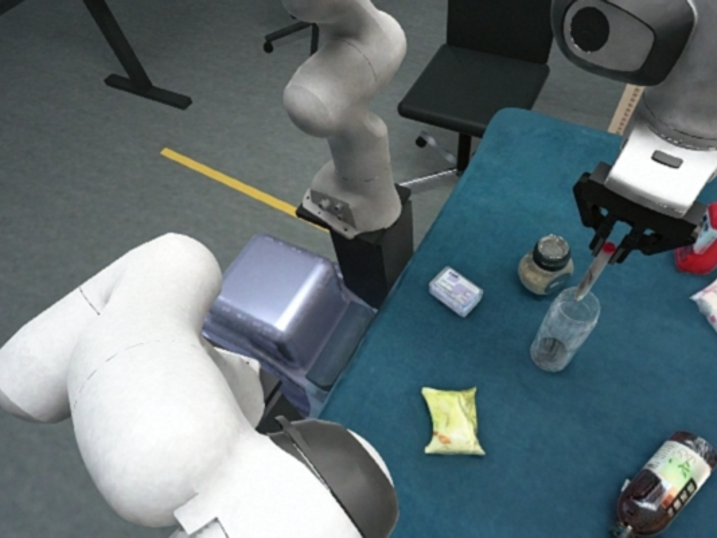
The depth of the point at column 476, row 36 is 169.1 cm.
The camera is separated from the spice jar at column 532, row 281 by 82.2 cm.
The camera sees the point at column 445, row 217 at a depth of 99.3 cm.
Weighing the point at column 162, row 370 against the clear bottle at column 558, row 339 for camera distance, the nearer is the point at column 162, row 370.
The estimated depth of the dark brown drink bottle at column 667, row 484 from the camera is 61.4 cm.
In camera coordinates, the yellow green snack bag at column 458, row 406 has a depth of 74.1 cm.
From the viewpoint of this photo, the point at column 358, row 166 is 83.7 cm away.
